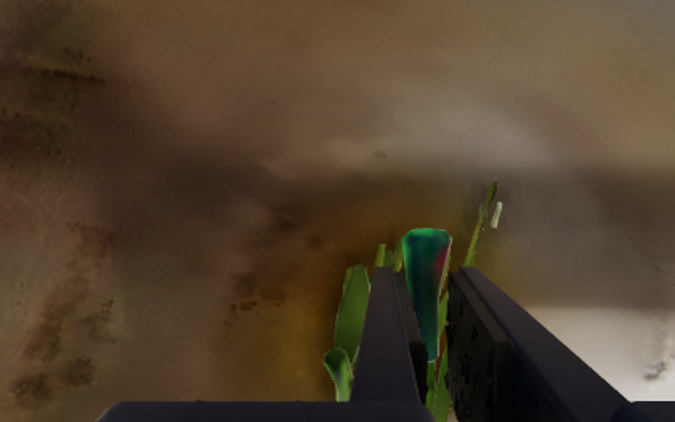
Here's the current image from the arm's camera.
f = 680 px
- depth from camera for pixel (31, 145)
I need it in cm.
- 14.6 cm.
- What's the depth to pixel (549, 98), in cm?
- 20.8 cm.
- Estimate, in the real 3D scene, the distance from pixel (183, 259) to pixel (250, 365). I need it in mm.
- 45 mm.
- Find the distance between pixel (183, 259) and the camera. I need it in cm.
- 19.7 cm.
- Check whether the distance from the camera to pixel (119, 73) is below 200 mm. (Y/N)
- Y.
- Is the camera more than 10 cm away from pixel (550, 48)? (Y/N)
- Y.
